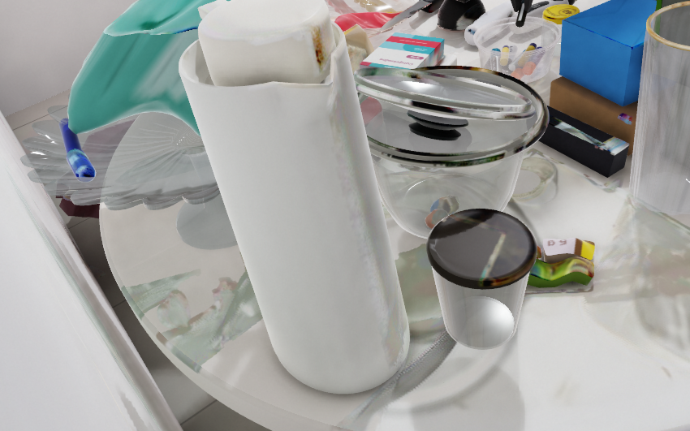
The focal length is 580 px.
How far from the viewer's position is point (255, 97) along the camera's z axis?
0.954 ft

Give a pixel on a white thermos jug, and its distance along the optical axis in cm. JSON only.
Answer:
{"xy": [286, 170], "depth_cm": 31.6}

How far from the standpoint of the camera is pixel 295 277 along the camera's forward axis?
36.5 centimetres

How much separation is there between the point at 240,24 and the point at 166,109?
0.829ft

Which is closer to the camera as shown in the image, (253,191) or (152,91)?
(253,191)

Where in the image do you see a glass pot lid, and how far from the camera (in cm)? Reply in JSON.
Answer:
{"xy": [454, 101], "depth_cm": 41.7}

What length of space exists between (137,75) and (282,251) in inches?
9.54

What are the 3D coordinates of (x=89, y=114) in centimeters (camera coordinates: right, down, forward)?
(-23.1, -9.2, 51.7)

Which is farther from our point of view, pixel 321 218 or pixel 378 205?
pixel 378 205

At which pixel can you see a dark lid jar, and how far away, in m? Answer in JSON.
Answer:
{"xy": [489, 278], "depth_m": 0.382}

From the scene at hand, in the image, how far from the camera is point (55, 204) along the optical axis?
6.476 ft

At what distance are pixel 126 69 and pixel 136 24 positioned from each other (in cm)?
5.0

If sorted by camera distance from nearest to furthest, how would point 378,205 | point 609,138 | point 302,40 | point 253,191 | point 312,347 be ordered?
point 302,40 < point 253,191 < point 378,205 < point 312,347 < point 609,138

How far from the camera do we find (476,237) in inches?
16.26

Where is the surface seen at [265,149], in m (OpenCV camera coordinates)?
(-0.042, -0.035, 0.309)

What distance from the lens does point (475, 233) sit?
416 mm

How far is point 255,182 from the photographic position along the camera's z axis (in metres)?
0.324

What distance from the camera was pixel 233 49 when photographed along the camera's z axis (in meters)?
0.292

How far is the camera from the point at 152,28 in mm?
510

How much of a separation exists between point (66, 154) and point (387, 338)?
1.070ft
